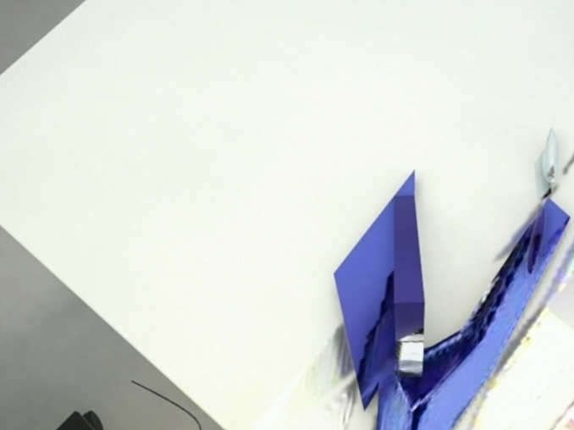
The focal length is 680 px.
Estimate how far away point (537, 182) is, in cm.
68.0
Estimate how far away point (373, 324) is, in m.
0.623
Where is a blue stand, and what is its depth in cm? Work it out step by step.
Pixel: (433, 386)
Endpoints: (339, 300), (488, 376)
Size in the image = √((488 − 339)² + (376 − 300)²) = 167 px
True size ≈ 14.8 cm
Depth = focal length × true size ÷ size in the image = 680 × 14.8 ÷ 167 = 60.3 cm
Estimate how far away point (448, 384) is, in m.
0.593
